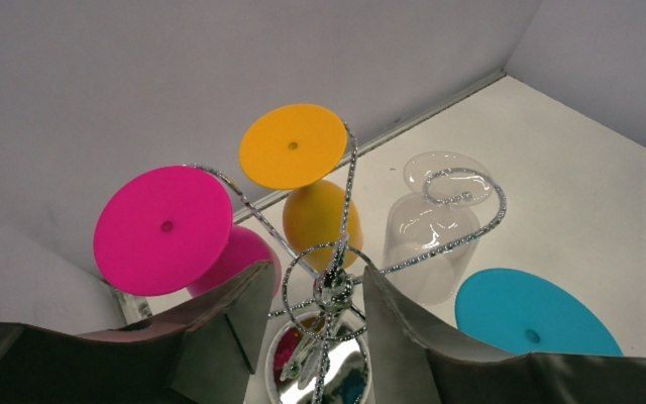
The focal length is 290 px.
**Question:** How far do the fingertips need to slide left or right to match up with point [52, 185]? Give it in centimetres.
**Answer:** Approximately 32.2cm to the left.

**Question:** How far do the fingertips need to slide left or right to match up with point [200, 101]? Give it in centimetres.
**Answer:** Approximately 17.1cm to the left.

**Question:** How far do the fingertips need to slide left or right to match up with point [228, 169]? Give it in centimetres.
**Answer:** Approximately 17.3cm to the left.

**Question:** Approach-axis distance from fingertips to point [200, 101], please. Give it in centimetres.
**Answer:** It's 28.0cm.

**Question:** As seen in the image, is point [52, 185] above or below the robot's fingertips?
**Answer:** Point [52, 185] appears above the robot's fingertips in the image.

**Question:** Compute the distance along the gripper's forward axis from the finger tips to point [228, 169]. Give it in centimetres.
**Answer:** 30.9cm along the approach axis.

